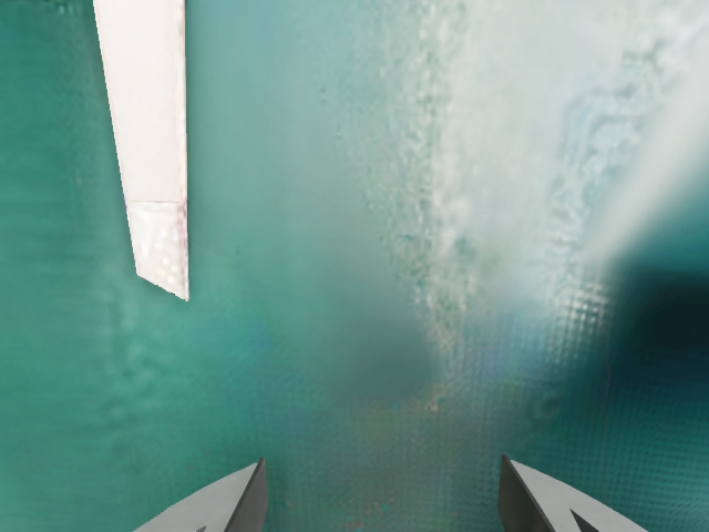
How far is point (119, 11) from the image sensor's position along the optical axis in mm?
125

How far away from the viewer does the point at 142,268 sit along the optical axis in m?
0.15

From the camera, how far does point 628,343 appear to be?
0.16 meters

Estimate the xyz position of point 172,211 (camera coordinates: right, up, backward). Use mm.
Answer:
(-36, 11, -141)

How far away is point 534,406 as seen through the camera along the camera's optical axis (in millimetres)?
166

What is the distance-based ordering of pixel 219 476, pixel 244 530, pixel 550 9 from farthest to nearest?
pixel 219 476
pixel 550 9
pixel 244 530

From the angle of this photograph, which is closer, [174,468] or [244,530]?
[244,530]

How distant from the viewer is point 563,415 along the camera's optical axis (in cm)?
16.7

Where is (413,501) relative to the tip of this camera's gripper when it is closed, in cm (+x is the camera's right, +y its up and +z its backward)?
(1.0, -2.8, -6.0)

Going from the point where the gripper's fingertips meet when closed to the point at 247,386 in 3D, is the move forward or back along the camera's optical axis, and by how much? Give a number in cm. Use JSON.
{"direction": "forward", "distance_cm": 4.6}

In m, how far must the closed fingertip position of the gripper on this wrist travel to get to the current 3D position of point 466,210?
0.06

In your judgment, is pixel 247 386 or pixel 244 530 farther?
pixel 247 386

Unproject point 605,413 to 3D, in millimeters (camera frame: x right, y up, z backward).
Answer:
(60, -35, -167)

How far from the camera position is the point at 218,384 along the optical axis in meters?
0.16

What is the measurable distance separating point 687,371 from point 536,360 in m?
0.04

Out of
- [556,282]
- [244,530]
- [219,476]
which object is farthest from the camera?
[219,476]

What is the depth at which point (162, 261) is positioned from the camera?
146 mm

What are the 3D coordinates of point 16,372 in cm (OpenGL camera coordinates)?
(-7.7, -2.4, -16.1)

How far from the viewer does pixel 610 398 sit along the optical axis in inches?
6.51

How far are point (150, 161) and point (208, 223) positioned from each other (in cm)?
1.8

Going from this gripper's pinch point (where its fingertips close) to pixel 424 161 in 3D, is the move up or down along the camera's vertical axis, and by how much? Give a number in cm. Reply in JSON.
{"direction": "up", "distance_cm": 5.2}

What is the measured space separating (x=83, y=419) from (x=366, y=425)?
6.6cm

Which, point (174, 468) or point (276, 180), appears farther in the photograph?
point (174, 468)

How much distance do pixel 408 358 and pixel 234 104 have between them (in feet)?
0.22

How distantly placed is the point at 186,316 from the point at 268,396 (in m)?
0.03

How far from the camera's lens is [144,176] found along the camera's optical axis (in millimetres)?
138

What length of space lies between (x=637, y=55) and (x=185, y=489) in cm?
14.2
